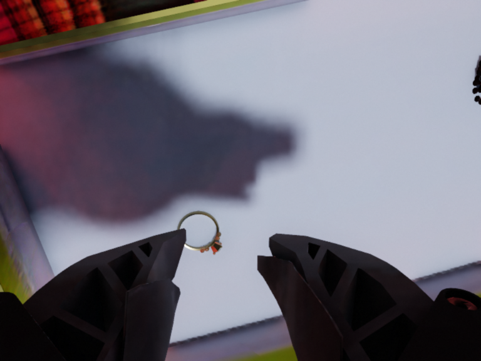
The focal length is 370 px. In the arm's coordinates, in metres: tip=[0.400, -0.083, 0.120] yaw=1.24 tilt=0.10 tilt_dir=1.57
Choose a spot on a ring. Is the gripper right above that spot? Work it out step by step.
Ring: pixel (212, 244)
Going straight down, the gripper lands at: (216, 205)
Gap right in the picture ≈ -0.002 m
Gap up in the picture ≈ -0.019 m
Picture right, in the arm's axes = (cos(yaw), sin(yaw)) = (cos(1.24), sin(1.24)) = (0.325, 0.946)
Picture up, in the arm's axes = (-sin(yaw), cos(yaw)) = (-0.946, 0.325)
Move = gap right * picture right + gap up * picture up = -0.002 * (0.325, 0.946) + (-0.019) * (-0.946, 0.325) = (0.017, -0.008) m
New position = tip + move = (0.400, -0.083) + (0.017, -0.008) = (0.417, -0.091) m
Distance to move = sqrt(0.017^2 + (-0.008)^2) = 0.019 m
Lined up (within 0.02 m)? 0.019 < 0.02, so yes
